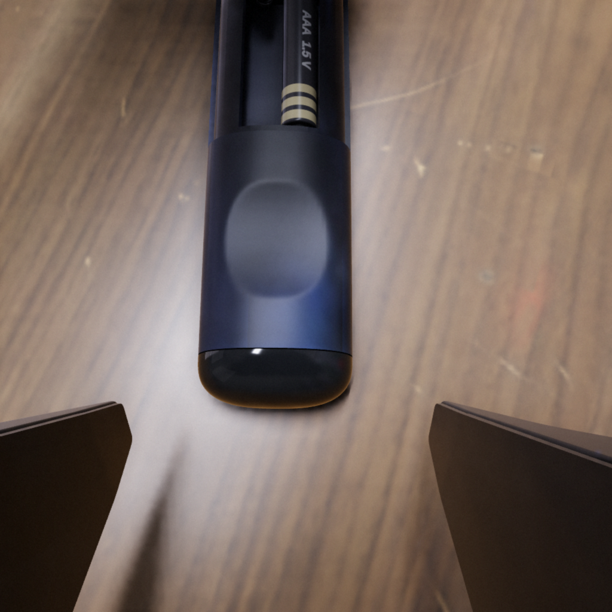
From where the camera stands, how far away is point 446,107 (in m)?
0.182

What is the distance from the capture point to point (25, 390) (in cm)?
15.7

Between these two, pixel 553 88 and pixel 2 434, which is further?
pixel 553 88

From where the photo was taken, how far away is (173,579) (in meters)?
0.148

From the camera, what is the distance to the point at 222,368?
0.142 metres

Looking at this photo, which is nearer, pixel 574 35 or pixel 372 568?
pixel 372 568

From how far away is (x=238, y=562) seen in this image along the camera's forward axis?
149 mm

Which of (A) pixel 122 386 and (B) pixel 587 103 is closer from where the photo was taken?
(A) pixel 122 386

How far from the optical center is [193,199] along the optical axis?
172mm

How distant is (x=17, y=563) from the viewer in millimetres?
75

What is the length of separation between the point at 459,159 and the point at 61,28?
0.135 meters

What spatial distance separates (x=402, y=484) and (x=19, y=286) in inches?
4.84

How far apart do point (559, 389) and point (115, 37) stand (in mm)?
176

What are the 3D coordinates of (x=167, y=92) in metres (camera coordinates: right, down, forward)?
(-0.044, -0.068, 0.180)

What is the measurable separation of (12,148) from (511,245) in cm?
15.6

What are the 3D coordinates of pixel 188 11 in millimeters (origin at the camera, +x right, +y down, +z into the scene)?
(-39, -97, 187)

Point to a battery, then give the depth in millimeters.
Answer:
(304,97), 159 millimeters

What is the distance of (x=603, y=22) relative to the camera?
0.191 metres
